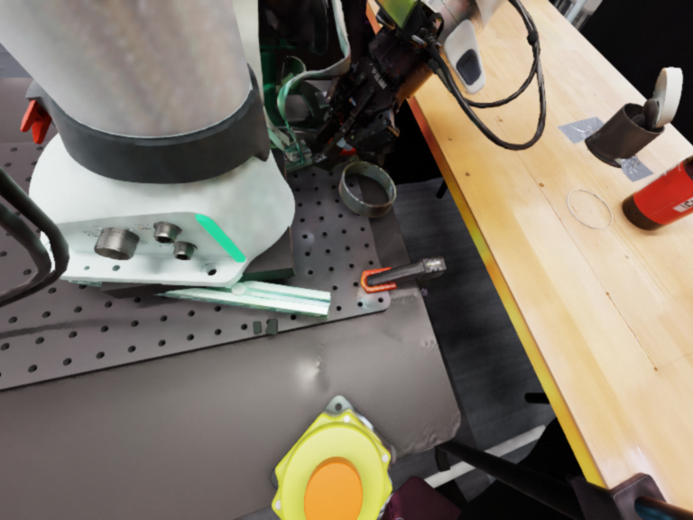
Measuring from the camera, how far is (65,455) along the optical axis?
270 millimetres

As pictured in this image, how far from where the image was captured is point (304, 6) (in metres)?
0.353

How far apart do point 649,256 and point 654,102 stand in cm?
26.8

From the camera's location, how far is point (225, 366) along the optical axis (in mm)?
301

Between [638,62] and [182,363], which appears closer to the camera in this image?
[182,363]

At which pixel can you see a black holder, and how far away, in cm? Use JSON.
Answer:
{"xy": [626, 146], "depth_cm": 42.0}

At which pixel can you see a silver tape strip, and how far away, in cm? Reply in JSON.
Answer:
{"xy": [586, 128], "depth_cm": 48.8}

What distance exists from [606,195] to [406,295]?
0.414 meters

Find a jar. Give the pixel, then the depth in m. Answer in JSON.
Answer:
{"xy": [677, 190], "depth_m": 0.319}

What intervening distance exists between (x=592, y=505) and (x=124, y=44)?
20.43 inches

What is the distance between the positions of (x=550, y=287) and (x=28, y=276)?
60.2 cm

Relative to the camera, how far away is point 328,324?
0.322 metres

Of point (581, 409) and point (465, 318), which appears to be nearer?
point (581, 409)

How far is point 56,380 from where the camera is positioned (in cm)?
29.5

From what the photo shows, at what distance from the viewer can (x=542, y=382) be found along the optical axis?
302mm

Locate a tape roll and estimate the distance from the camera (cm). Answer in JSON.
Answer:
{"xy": [372, 210], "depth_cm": 36.4}

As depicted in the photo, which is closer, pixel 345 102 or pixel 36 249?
pixel 36 249

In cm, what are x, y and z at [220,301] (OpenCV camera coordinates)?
(-12.3, 4.2, 30.0)

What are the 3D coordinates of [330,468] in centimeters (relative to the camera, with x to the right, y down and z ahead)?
(-0.7, 14.2, 18.7)

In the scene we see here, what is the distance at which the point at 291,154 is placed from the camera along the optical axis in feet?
1.251

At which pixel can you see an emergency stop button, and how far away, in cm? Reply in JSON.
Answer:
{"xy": [340, 472], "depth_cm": 18.6}

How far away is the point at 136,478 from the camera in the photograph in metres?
0.262
